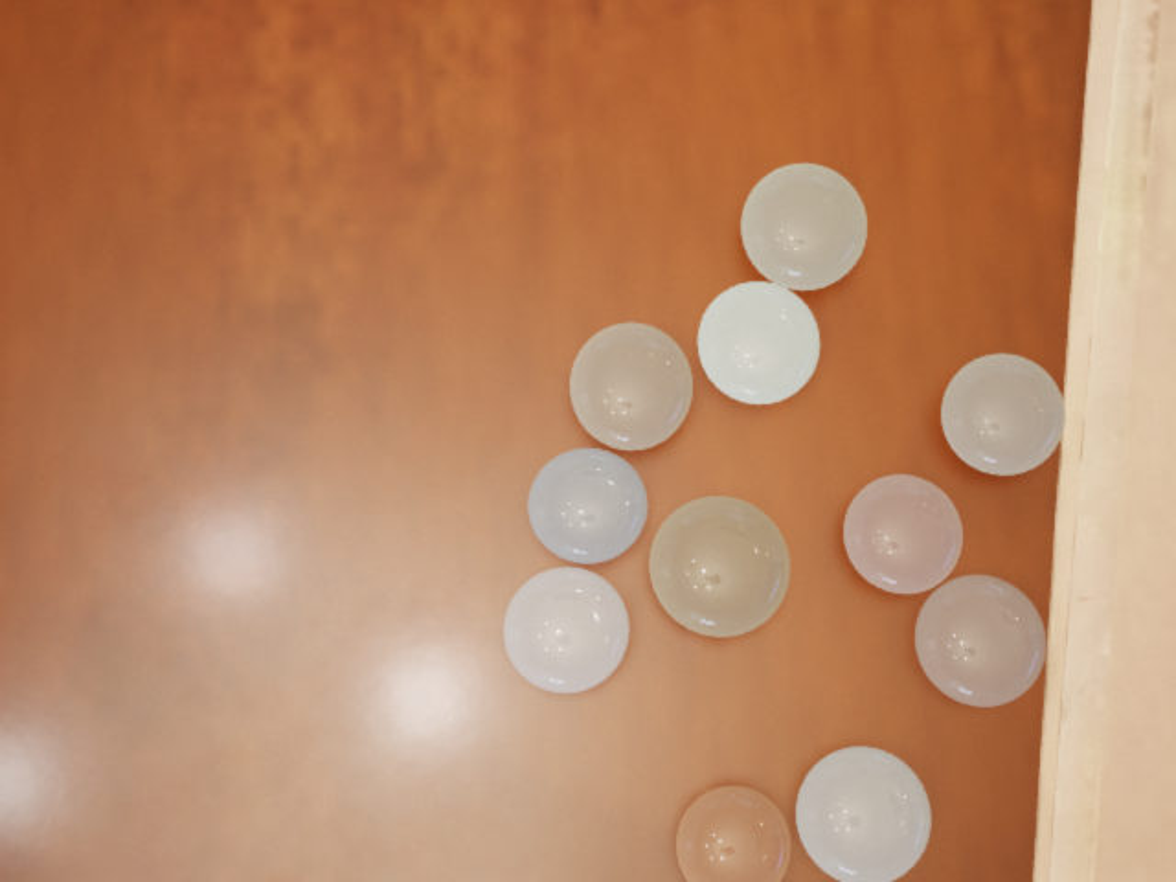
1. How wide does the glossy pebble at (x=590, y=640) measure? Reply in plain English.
About 1.9 centimeters.
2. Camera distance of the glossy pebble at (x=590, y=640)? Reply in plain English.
The depth is 17.7 centimeters.
